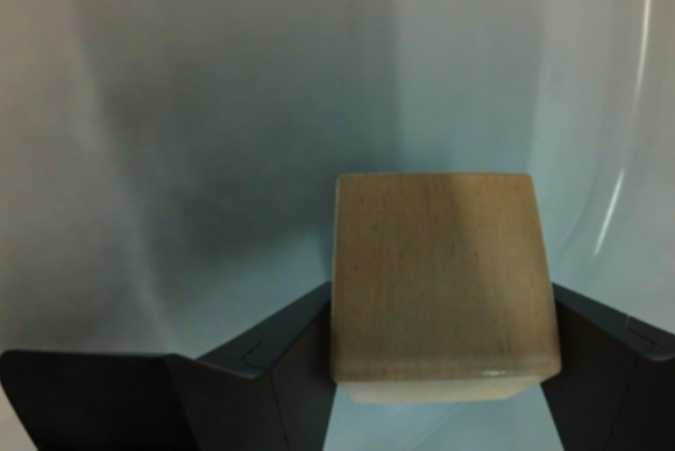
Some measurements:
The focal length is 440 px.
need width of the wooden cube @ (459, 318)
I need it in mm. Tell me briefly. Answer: A gripper closing on the wooden cube @ (459, 318) needs an opening of about 44 mm.
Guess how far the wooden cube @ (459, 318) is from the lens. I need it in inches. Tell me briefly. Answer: From where the picture was taken, the wooden cube @ (459, 318) is about 3.2 in away.
